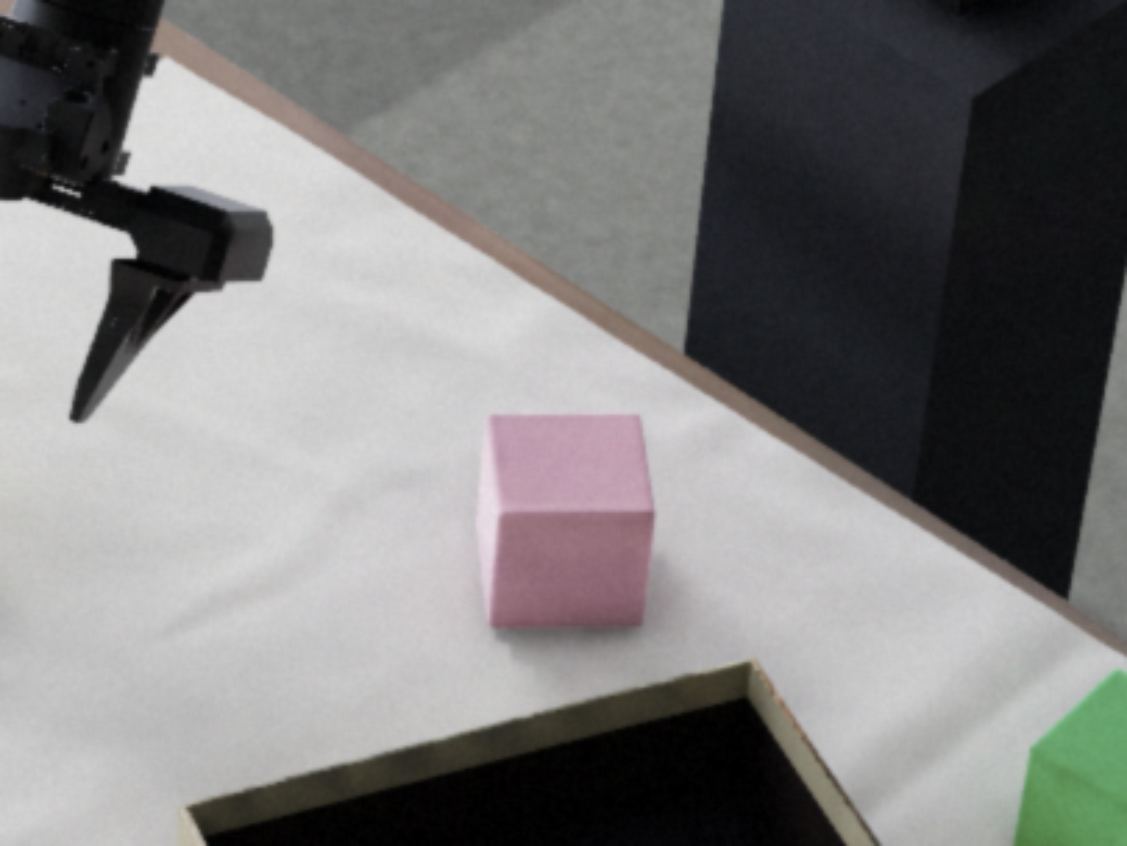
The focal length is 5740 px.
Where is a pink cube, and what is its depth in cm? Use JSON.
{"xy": [541, 530], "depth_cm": 225.7}
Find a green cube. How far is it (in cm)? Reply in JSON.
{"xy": [1114, 788], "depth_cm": 214.6}
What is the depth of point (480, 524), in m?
2.32
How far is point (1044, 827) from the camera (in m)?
2.18
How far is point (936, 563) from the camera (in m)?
2.33
